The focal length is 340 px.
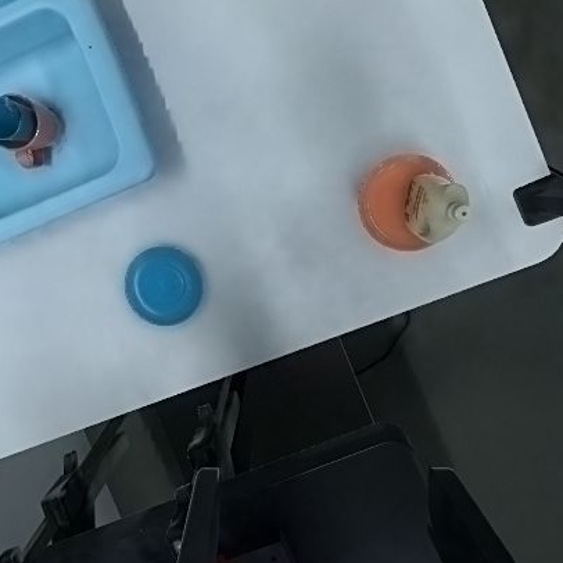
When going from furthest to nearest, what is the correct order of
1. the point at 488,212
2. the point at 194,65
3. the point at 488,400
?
the point at 488,400, the point at 488,212, the point at 194,65

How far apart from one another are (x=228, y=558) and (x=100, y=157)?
409 millimetres

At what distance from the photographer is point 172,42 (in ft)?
1.11

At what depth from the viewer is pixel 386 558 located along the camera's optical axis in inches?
15.85

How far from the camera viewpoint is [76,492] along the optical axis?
46.3cm

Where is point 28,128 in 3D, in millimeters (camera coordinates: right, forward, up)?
(-258, 297, 157)

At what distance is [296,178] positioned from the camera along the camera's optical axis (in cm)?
39.4

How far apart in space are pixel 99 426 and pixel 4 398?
2.903 ft

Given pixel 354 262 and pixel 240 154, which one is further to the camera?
pixel 354 262

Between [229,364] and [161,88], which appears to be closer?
[161,88]

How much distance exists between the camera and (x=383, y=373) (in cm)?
121.9

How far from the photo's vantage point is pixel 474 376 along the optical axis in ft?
4.01

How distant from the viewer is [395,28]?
1.114ft

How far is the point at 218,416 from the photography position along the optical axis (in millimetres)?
490

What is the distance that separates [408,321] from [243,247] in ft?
2.81

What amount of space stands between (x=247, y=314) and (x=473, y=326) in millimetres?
956

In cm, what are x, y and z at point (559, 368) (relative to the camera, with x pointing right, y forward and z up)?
(82.6, 121.5, -21.1)
